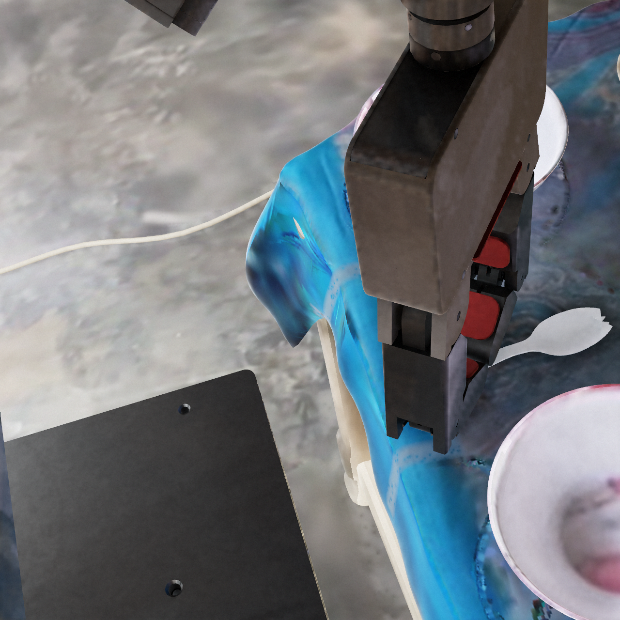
What's the camera depth reading for the spot at column 129, row 479?
Answer:
~86.9 centimetres
ok so the white spork at column 560, row 332 and the spot at column 57, row 188, which one is further away from the camera in this shot
Answer:
the spot at column 57, row 188
How much farther from the viewer is the spot at column 121, row 157 than the spot at column 480, row 268?
Answer:
~87.7 centimetres
